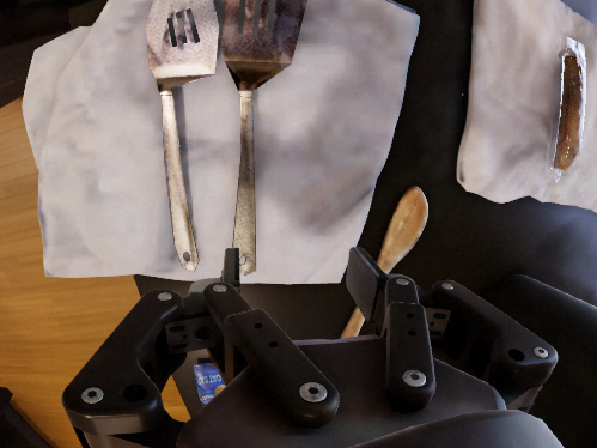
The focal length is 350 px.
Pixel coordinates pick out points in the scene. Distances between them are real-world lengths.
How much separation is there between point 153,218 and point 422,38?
0.963 ft

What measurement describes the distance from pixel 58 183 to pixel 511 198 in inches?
18.33

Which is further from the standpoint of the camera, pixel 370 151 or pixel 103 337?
pixel 103 337

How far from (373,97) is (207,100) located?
0.138 meters

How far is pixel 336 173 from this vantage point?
0.953ft

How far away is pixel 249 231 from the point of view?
0.959 feet

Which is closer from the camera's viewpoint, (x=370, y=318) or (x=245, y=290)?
(x=370, y=318)

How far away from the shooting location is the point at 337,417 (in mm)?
71

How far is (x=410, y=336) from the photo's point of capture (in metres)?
0.091

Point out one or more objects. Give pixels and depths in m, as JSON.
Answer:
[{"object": "towel", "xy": [521, 24], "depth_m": 0.276}, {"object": "packaged snack stick", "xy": [571, 79], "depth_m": 0.298}, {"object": "wooden spoon", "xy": [406, 234], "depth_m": 0.337}]

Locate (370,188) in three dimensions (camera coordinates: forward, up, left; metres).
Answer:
(0.298, 0.030, -0.063)

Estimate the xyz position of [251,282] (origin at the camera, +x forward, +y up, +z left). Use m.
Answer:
(0.321, -0.055, 0.043)

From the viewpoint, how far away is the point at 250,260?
12.11 inches

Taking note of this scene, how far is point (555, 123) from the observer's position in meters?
0.335

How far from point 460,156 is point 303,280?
200mm

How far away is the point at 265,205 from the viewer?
11.52 inches

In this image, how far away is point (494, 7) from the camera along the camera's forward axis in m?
0.265

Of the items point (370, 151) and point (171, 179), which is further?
point (370, 151)
